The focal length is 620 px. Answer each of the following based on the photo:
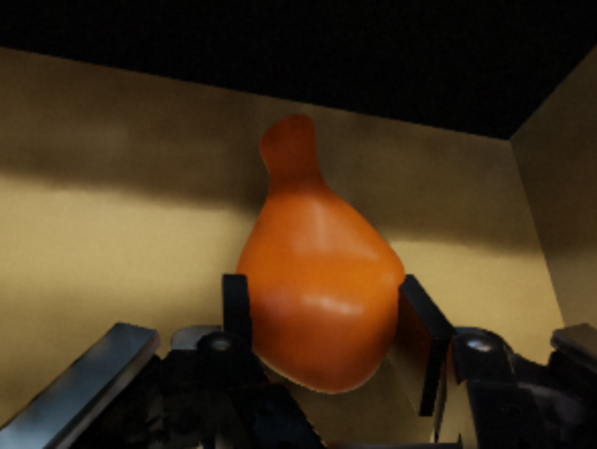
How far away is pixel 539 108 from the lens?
10.02 inches

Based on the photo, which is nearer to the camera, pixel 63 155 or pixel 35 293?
pixel 35 293

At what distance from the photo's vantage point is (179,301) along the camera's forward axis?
0.174m

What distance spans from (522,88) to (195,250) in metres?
0.138

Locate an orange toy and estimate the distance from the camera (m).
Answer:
(313, 234), 0.163 m

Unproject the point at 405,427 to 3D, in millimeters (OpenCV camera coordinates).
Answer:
(30, 58, 176)

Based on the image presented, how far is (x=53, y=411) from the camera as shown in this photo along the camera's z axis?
0.297ft

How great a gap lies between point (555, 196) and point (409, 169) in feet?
0.169

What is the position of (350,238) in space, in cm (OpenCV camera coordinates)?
(1.3, 0.4, 16.5)

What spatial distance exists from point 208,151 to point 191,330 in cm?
8.7

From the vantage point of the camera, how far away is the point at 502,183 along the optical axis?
25.1cm

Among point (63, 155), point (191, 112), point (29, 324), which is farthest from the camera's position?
point (191, 112)

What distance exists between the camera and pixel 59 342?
0.155 meters

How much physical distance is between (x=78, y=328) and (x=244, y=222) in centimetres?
6.5

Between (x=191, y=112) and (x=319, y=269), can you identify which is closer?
(x=319, y=269)

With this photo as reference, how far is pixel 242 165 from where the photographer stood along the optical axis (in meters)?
0.213

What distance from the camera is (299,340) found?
15.4 cm

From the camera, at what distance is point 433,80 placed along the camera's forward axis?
239 millimetres
